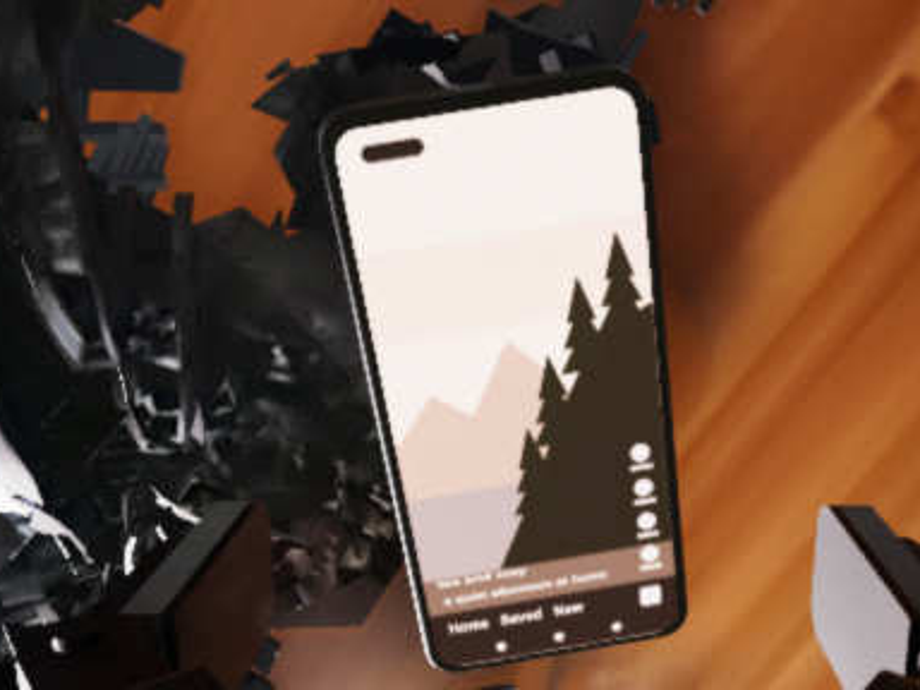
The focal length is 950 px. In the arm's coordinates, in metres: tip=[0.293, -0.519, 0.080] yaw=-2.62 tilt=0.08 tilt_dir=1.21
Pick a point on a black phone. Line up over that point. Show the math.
Black phone: pixel (477, 386)
Spot straight below the gripper: (567, 363)
Gap right in the picture: about -0.023 m
Gap up in the picture: about -0.006 m
Picture right, in the arm's axes = (cos(yaw), sin(yaw)) = (cos(-2.62), sin(-2.62)) = (-0.867, -0.498)
Picture up, in the arm's axes = (-sin(yaw), cos(yaw)) = (0.498, -0.867)
Move = gap right * picture right + gap up * picture up = -0.023 * (-0.867, -0.498) + (-0.006) * (0.498, -0.867) = (0.017, 0.017) m
Target = tip + move = (0.293, -0.519) + (0.017, 0.017) = (0.310, -0.502) m
Length of the move = sqrt(0.017^2 + 0.017^2) = 0.024 m
Already lined up (within 0.02 m)? 0.024 >= 0.02, so no
